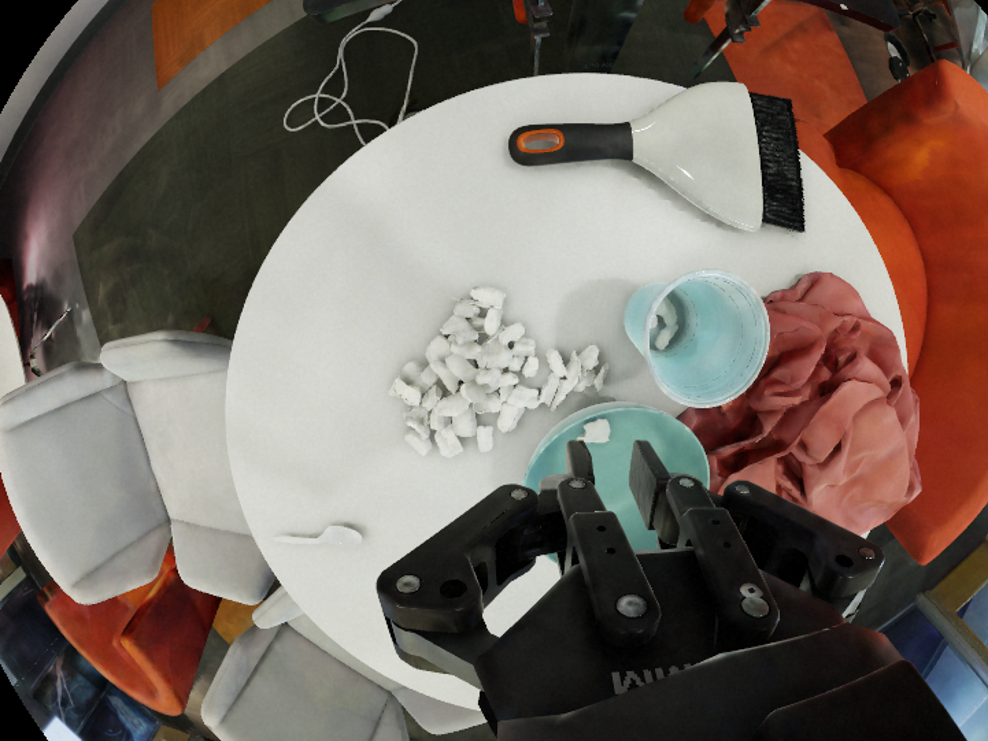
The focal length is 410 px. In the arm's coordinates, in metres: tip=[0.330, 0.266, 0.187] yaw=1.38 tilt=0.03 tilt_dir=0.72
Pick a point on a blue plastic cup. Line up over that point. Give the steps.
Blue plastic cup: at (707, 352)
Where the gripper would land: (561, 358)
Offset right in the image ≈ 0.117 m
Offset up in the image ≈ 0.020 m
Image right, in the arm's axes = (cos(yaw), sin(yaw)) = (cos(1.38), sin(1.38)) = (0.190, 0.982)
Image up, in the arm's axes = (-sin(yaw), cos(yaw)) = (-0.982, 0.190)
Move = offset right · image right + offset up · image up = 0.117 · (0.190, 0.982) + 0.020 · (-0.982, 0.190) = (0.003, 0.119) m
New position = tip + move = (0.330, 0.266) + (0.003, 0.119) = (0.333, 0.385) m
Length of the move = √(0.003² + 0.119²) = 0.119 m
Lined up before the move (within 0.02 m)? 0.119 ≥ 0.02, so no
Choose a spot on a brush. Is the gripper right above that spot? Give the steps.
Brush: at (718, 129)
Where the gripper would land: (561, 358)
Offset right in the image ≈ 0.130 m
Offset up in the image ≈ 0.216 m
Image right, in the arm's axes = (cos(yaw), sin(yaw)) = (cos(1.38), sin(1.38)) = (0.190, 0.982)
Image up, in the arm's axes = (-sin(yaw), cos(yaw)) = (-0.982, 0.190)
Move = offset right · image right + offset up · image up = 0.130 · (0.190, 0.982) + 0.216 · (-0.982, 0.190) = (-0.187, 0.169) m
New position = tip + move = (0.330, 0.266) + (-0.187, 0.169) = (0.143, 0.435) m
Length of the move = √((-0.187)² + 0.169²) = 0.252 m
Lined up (within 0.02 m)? 0.252 ≥ 0.02, so no
